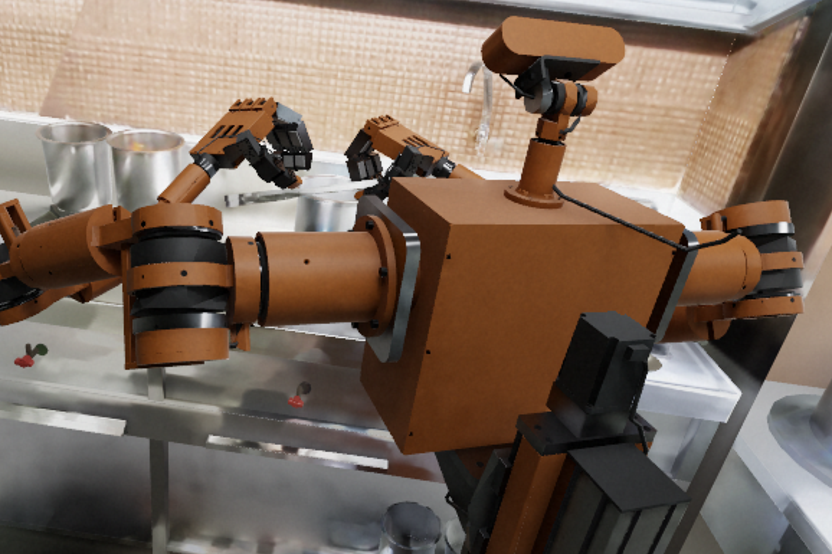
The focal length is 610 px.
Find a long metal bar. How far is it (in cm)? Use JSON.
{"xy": [318, 456], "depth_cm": 146.8}
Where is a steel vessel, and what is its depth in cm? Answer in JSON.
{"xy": [396, 548], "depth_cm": 164.6}
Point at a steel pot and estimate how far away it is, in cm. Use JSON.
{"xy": [72, 146], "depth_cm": 166.5}
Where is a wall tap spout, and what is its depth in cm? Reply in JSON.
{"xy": [468, 79], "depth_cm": 157.8}
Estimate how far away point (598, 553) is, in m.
0.576
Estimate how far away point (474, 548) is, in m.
0.721
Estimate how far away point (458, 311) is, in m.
0.656
